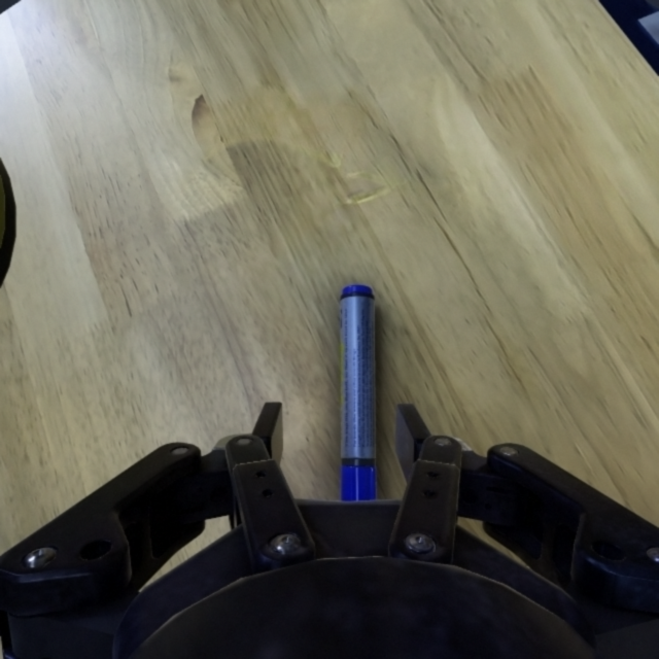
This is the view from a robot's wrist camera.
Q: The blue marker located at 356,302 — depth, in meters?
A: 0.23 m.
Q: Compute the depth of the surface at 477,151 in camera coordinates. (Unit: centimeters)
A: Depth: 27 cm.
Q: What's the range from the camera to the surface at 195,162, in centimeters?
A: The camera is 28 cm from the surface at 195,162.
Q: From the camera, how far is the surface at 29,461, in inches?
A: Its depth is about 9 in.
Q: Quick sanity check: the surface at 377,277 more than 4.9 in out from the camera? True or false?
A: true
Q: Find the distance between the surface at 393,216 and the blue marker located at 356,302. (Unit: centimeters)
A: ~7 cm
